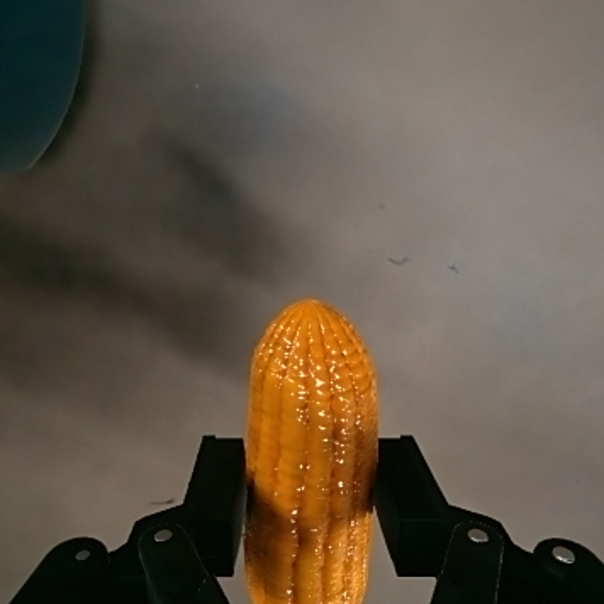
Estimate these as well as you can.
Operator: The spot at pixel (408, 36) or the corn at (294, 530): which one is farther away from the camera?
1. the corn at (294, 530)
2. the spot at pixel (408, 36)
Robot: 2
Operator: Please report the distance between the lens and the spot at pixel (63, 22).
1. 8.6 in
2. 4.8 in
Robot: 1
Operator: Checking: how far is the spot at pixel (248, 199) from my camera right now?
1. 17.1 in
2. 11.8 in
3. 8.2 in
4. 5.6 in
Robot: 2
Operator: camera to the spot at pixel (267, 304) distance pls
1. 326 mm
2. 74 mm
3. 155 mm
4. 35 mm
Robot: 1
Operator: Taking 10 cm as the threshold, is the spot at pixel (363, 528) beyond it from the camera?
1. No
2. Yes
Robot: 2
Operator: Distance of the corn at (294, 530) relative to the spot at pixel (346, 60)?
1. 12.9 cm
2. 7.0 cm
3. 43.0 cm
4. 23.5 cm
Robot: 4
